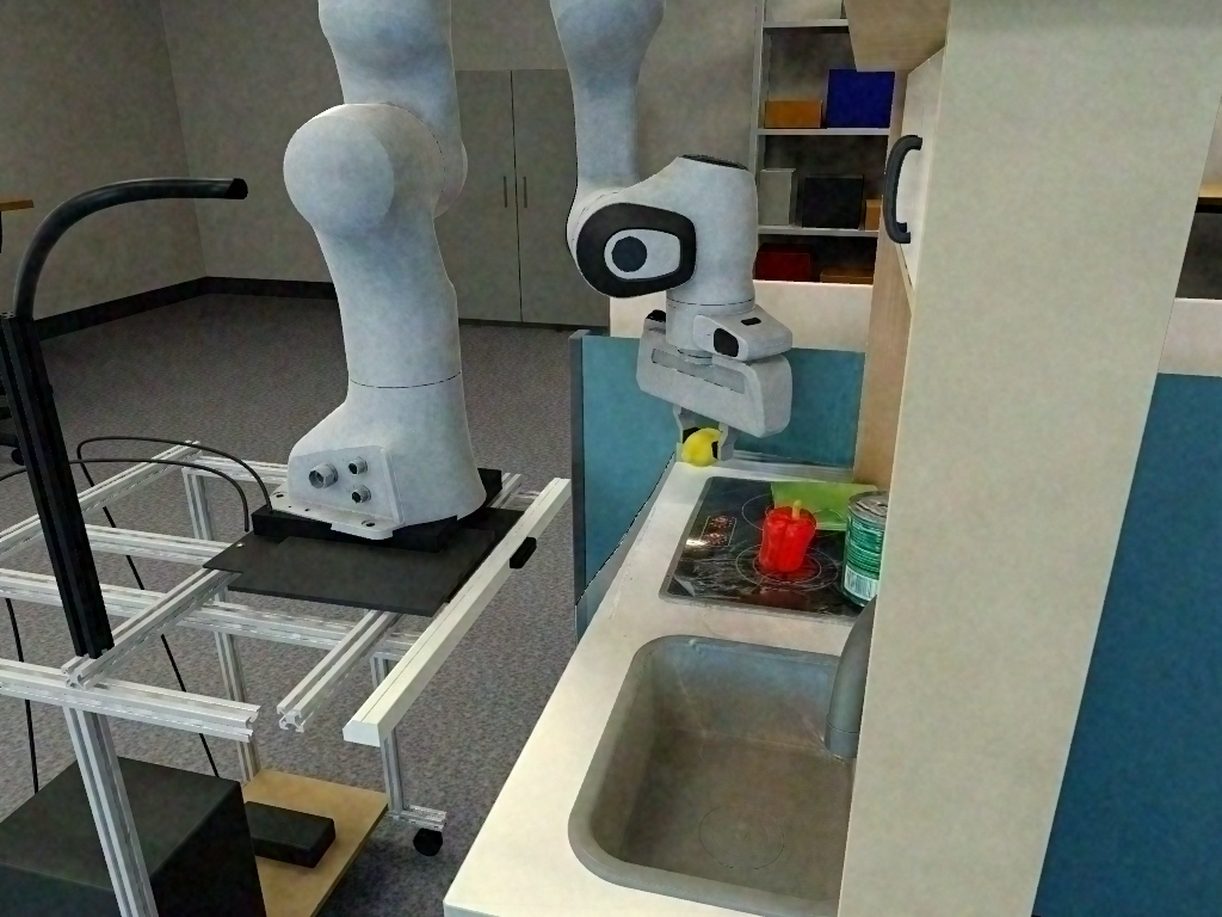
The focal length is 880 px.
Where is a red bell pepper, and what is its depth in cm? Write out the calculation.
Pixel: (796, 523)
Endpoints: (782, 571), (792, 506)
Apparent size = √((792 - 782)² + (571 - 506)²) = 66 px
Actual size ≈ 5.9 cm
Distance from the camera = focal length · actual size / apparent size = 880 · 5.9 / 66 = 78.7 cm
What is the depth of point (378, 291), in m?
0.785
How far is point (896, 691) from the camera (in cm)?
36.3
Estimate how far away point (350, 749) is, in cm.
152.8
